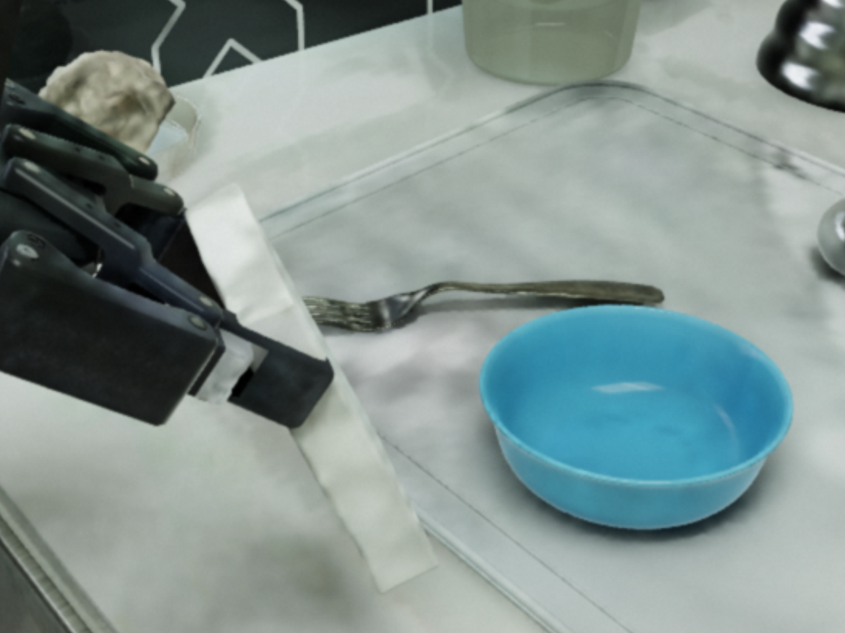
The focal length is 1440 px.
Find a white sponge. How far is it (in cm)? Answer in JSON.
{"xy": [356, 485], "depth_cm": 41.9}
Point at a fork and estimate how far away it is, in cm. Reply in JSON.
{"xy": [402, 308], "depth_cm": 66.2}
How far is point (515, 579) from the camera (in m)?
0.518
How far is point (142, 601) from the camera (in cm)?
51.8
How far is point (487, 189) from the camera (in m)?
0.774
